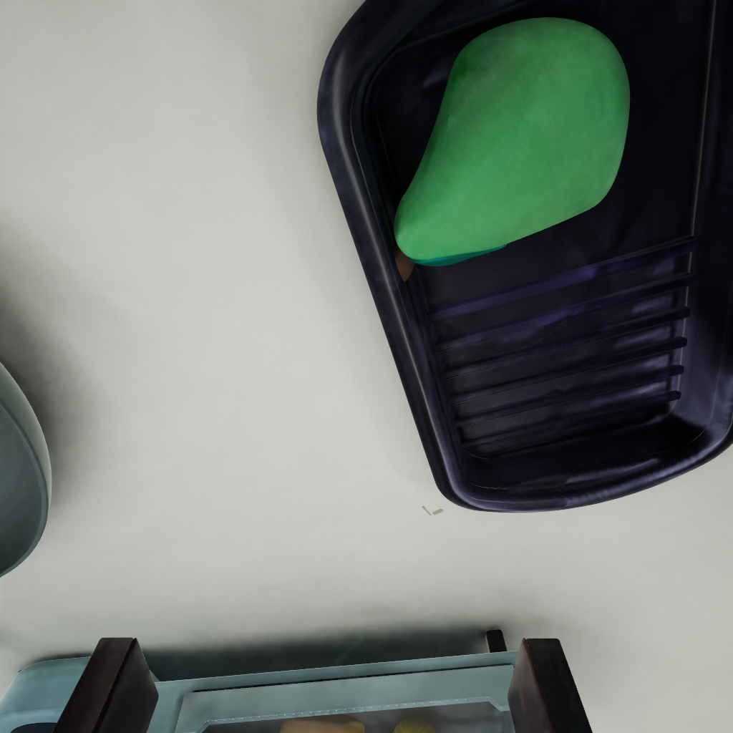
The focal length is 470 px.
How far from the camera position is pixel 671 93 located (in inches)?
6.70

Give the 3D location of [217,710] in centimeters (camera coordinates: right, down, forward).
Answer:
(-10.8, 24.9, 34.2)

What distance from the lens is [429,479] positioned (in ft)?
0.945

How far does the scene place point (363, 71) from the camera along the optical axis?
14.0 cm

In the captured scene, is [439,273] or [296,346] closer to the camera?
[439,273]

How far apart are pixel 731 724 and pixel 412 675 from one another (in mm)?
460

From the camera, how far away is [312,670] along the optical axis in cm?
35.9

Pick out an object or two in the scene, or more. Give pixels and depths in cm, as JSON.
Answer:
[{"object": "green toy produce", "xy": [498, 110], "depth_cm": 12.5}]

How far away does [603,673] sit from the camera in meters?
0.450

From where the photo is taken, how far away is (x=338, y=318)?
222 mm

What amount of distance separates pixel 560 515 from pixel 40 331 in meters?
0.316

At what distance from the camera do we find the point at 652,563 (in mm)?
346

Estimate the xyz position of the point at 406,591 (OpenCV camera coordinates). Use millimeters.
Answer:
(31, 171, 359)

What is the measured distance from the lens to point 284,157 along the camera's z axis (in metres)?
0.181

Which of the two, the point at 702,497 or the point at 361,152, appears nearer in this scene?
the point at 361,152

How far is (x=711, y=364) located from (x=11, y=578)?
455mm

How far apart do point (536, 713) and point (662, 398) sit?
0.216m
